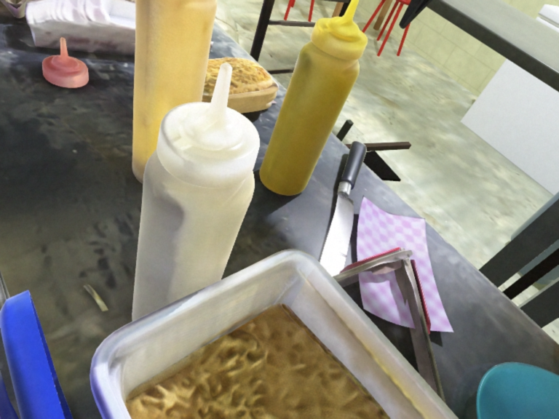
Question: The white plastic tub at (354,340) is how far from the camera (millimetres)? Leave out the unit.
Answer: 286

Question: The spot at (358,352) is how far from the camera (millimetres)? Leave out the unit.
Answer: 286

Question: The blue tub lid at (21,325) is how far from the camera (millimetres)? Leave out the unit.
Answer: 133

